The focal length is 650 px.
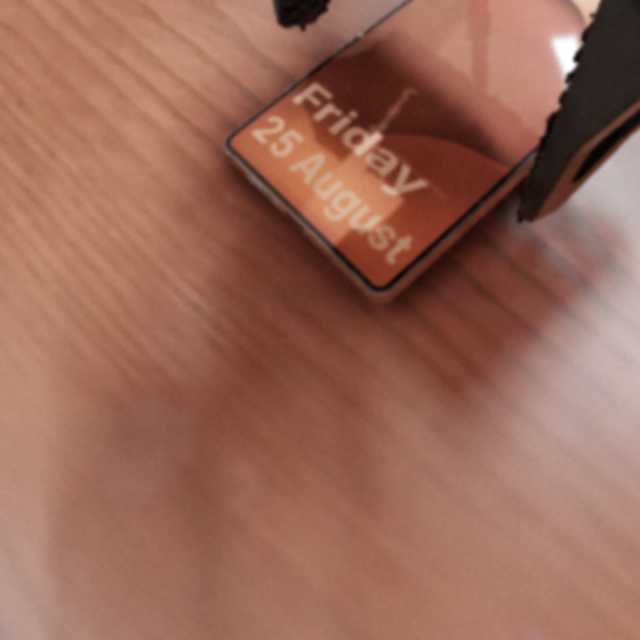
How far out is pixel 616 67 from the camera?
0.109 meters

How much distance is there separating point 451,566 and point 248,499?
0.059 metres

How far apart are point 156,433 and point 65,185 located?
10.0 centimetres

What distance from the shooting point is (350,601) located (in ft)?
0.544

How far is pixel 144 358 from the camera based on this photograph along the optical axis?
196mm

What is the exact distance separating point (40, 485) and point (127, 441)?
33 mm

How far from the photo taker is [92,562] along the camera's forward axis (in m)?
0.177

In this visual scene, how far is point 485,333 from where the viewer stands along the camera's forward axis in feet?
0.609

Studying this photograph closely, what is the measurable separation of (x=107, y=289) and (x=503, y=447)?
0.436ft

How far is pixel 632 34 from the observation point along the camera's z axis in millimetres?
101

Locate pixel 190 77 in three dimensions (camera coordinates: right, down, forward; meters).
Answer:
(-0.049, -0.092, 0.232)

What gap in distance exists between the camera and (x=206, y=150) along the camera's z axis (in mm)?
219

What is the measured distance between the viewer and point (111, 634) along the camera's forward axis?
16.9 centimetres

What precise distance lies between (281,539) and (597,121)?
0.132 metres

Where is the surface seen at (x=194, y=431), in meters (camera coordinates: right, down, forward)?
(-0.036, 0.033, 0.187)

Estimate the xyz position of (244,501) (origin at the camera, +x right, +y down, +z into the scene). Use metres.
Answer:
(-0.021, 0.051, 0.178)

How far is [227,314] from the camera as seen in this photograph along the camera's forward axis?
198 millimetres
